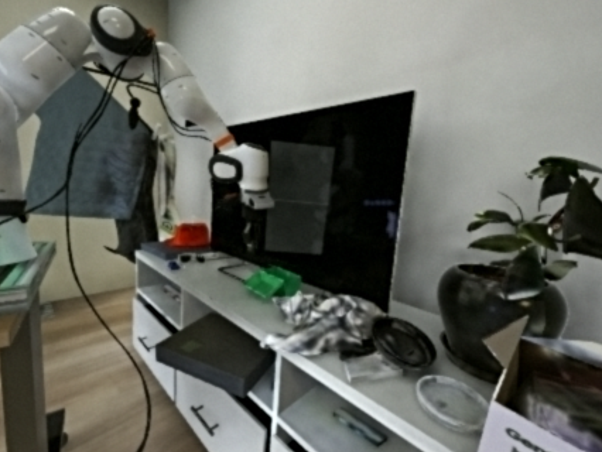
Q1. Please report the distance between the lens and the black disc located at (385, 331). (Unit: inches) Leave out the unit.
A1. 23.6

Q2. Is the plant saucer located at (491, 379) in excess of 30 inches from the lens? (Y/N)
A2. N

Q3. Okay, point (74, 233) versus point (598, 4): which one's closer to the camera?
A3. point (598, 4)

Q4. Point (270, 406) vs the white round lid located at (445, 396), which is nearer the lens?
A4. white round lid located at (445, 396)

